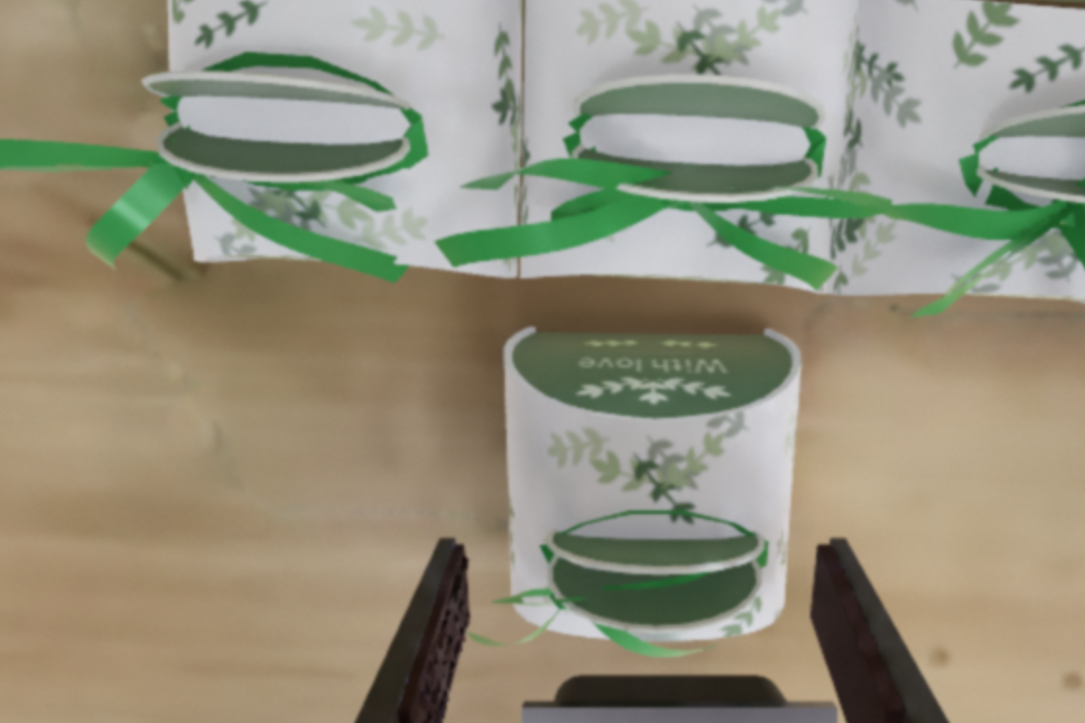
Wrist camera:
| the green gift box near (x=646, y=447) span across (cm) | 6.5 |
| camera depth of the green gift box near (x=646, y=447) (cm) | 18.5 |
